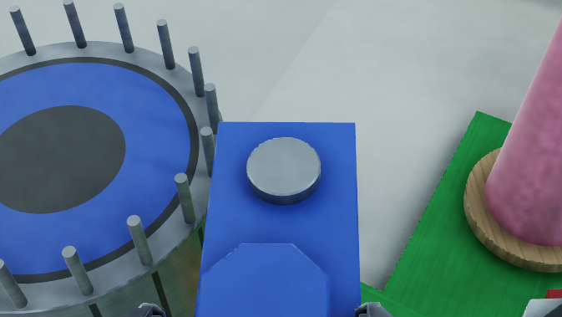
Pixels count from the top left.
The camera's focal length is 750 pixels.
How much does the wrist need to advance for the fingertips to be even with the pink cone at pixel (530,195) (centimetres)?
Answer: 13.6cm
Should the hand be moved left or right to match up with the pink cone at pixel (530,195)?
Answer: right
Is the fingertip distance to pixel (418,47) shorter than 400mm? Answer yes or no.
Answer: yes
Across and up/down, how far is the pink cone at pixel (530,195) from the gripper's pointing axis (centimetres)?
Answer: right by 7.8cm, down by 7.1cm
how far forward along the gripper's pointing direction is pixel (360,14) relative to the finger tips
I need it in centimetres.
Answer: 28.7cm
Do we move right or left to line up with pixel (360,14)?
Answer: right
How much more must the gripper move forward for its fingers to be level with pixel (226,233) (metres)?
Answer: 0.015m
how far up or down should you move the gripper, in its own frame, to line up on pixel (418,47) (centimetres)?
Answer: down by 6.9cm
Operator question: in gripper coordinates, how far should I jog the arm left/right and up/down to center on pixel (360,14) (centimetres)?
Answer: right by 2.7cm, down by 6.0cm
